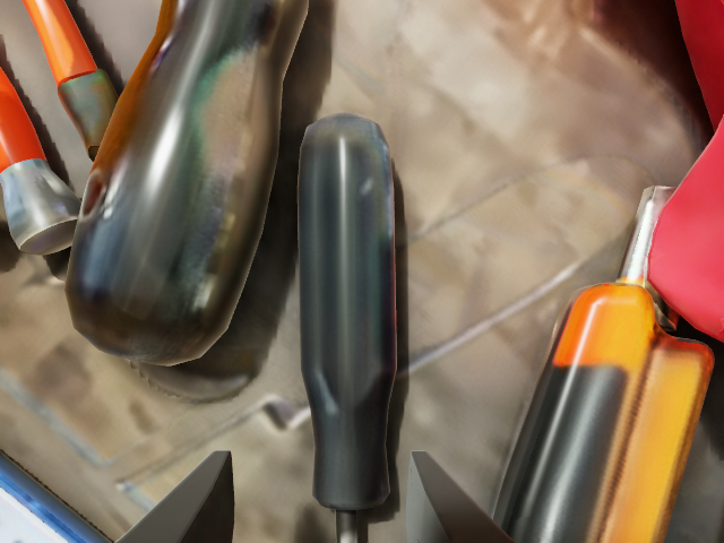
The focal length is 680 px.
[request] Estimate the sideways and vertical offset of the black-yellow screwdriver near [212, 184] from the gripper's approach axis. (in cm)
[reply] left: 1.9 centimetres, up: 4.2 centimetres
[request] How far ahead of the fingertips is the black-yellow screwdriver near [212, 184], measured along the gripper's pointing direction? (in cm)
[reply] approx. 3.0 centimetres
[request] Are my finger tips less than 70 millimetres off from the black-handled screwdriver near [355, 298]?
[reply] yes
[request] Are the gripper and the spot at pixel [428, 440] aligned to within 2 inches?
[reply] yes
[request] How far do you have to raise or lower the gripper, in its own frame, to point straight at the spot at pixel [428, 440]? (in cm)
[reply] down: 1.9 centimetres
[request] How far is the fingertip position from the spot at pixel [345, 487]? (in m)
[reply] approx. 0.023 metres
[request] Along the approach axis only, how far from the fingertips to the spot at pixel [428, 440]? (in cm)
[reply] approx. 3.3 centimetres
